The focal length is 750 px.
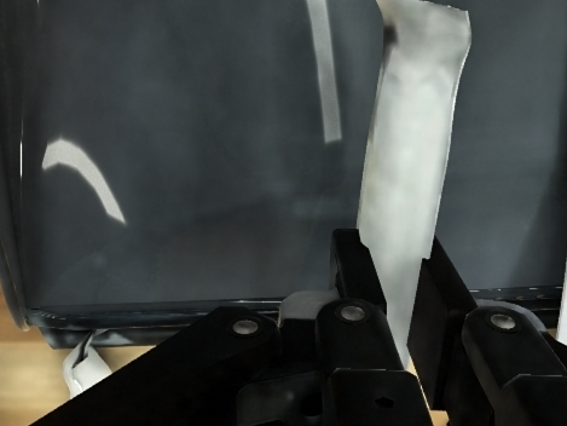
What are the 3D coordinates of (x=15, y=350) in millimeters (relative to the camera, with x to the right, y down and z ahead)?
(-81, 41, 225)

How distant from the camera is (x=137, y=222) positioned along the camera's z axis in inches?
7.70

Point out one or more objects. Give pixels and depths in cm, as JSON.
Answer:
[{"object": "wrapped straw", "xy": [444, 34], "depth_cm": 13.7}]

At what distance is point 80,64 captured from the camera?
179 millimetres

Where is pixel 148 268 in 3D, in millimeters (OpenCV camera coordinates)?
(-37, 15, 204)

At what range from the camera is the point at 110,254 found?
0.20m

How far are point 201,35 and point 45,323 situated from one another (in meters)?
0.10

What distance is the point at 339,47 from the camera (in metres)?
0.17

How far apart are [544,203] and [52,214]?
128mm

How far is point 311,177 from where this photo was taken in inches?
7.35

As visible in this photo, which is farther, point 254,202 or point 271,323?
point 254,202

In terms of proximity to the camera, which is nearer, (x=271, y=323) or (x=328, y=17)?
(x=271, y=323)

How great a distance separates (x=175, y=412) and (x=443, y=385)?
58 millimetres

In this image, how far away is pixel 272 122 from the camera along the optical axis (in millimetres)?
182

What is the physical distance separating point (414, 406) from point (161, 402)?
1.29 inches

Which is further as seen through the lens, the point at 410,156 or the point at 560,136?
the point at 560,136

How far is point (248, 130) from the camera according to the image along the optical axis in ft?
0.60

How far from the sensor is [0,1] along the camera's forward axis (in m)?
0.17
